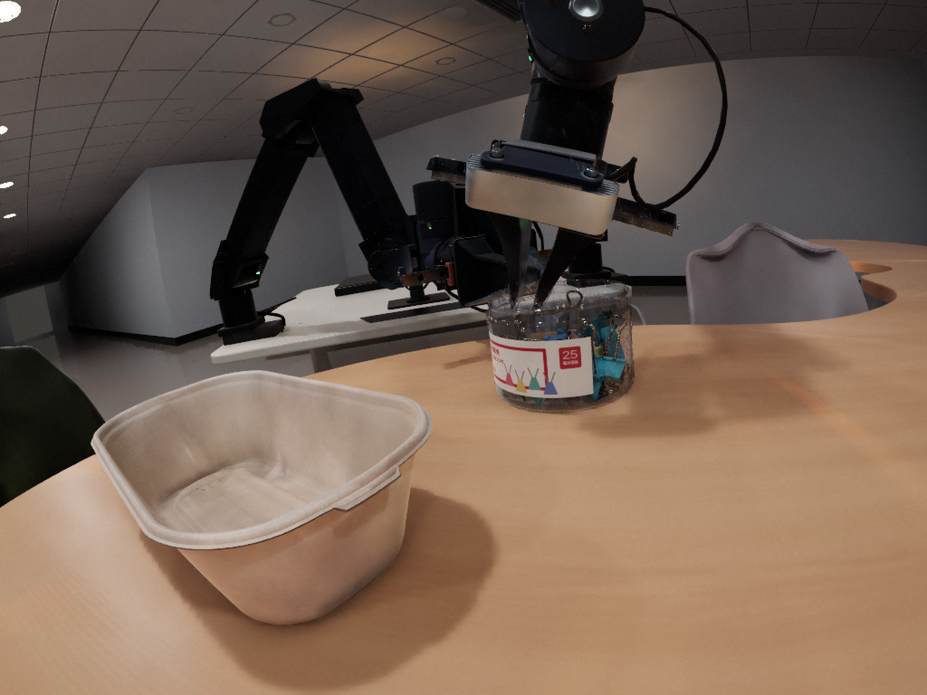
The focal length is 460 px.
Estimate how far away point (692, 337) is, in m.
0.390
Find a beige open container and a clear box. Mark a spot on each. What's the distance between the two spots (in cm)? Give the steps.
Beige open container: at (267, 478), depth ≈ 23.4 cm
Clear box: at (554, 369), depth ≈ 26.9 cm
Gap in the image plane ≈ 17.5 cm
Depth gap = 26.9 − 23.4 = 3.5 cm
Straight-line distance = √(gap in the image plane² + depth gap²) = √(17.5² + 3.5²) = 17.8 cm
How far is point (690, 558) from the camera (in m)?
0.137
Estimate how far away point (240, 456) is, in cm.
25.5
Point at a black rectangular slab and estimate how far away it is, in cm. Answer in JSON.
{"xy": [350, 287], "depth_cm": 106.3}
